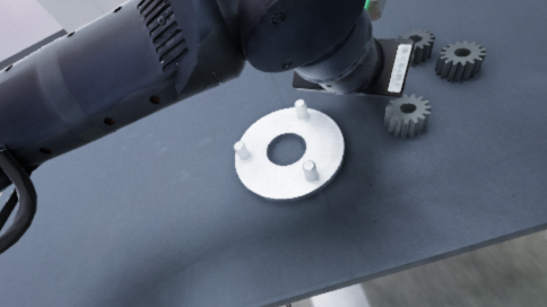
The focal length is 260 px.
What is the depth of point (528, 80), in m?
0.276
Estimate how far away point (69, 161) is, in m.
0.483
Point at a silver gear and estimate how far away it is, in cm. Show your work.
Location: (417, 111)
Opposite edges: (401, 134), (413, 93)
Size in the image = sqrt((413 - 401)^2 + (134 - 93)^2) = 43 px
True size ≈ 4.6 cm
Depth = focal length * true size / size in the image = 260 * 4.6 / 43 = 27.8 cm
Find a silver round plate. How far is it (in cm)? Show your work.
Location: (288, 184)
Opposite edges: (240, 179), (340, 129)
Size in the image = sqrt((340 - 240)^2 + (179 - 129)^2) = 112 px
True size ≈ 13.5 cm
Depth = focal length * true size / size in the image = 260 * 13.5 / 112 = 31.3 cm
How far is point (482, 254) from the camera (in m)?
0.922
